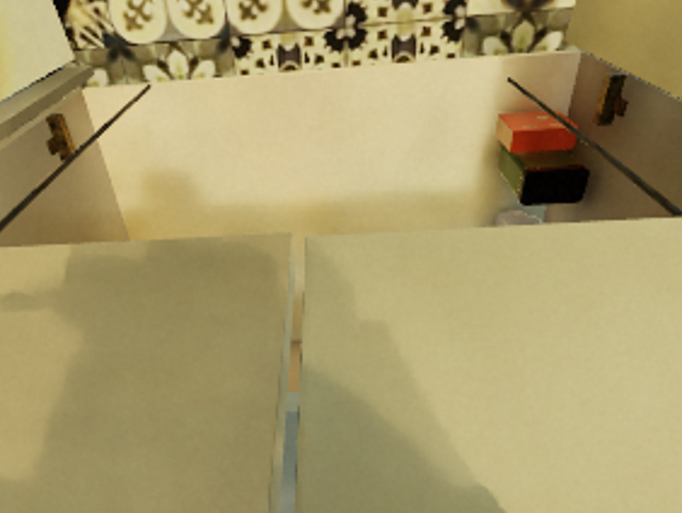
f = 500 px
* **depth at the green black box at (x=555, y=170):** 0.783 meters
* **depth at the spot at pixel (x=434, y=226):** 0.974 meters
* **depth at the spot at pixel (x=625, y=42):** 0.668 meters
